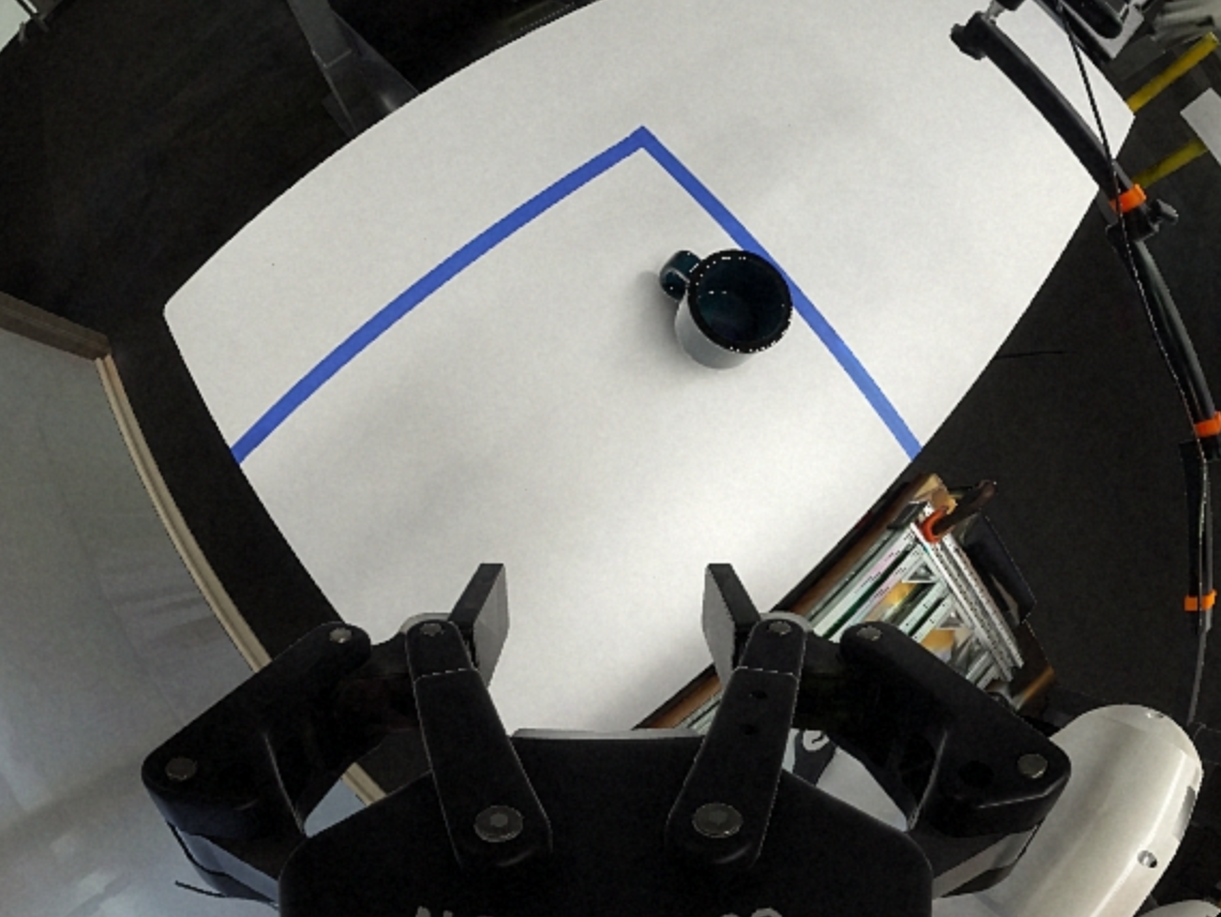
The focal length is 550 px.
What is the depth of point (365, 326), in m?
0.563
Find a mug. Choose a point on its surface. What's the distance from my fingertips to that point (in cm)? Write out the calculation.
Where the fingertips would meet: at (605, 590), depth ≈ 15.3 cm
Mug: at (744, 294), depth ≈ 56.5 cm
Forward = object depth - fingertip depth = 56.5 - 15.3 = 41.2 cm
Right of the fingertips ≈ 15.0 cm
Down from the fingertips ≈ -17.9 cm
Straight-line distance = √(forward² + right² + down²) = √(41.2² + 15.0² + (-17.9)²) = 47.4 cm
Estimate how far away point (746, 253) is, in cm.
50.0
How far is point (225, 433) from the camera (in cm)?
53.4
